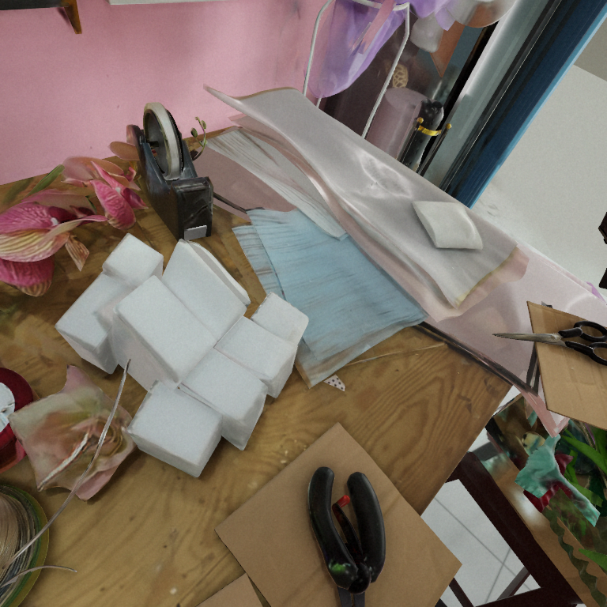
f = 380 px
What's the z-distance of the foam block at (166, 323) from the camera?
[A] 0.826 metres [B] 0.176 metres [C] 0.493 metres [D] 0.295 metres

[D]

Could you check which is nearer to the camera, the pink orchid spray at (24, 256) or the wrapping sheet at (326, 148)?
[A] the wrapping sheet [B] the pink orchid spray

[B]

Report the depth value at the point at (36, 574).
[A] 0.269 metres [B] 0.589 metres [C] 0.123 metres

[A]

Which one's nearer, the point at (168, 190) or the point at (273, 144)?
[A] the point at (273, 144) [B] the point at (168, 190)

[B]

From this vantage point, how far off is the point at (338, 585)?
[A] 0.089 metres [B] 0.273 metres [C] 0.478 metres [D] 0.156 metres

[B]

